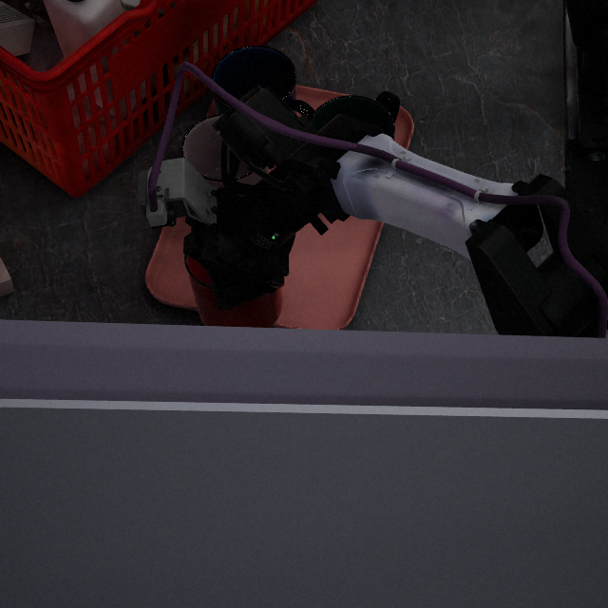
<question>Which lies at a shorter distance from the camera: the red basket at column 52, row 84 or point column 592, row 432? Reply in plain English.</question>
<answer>Out of the red basket at column 52, row 84 and point column 592, row 432, closest to the camera is point column 592, row 432.</answer>
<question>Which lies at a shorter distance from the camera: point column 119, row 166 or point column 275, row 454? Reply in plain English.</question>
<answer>Out of point column 119, row 166 and point column 275, row 454, closest to the camera is point column 275, row 454.</answer>
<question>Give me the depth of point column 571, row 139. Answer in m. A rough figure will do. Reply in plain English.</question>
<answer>Seen from the camera, point column 571, row 139 lies at a depth of 2.4 meters.</answer>
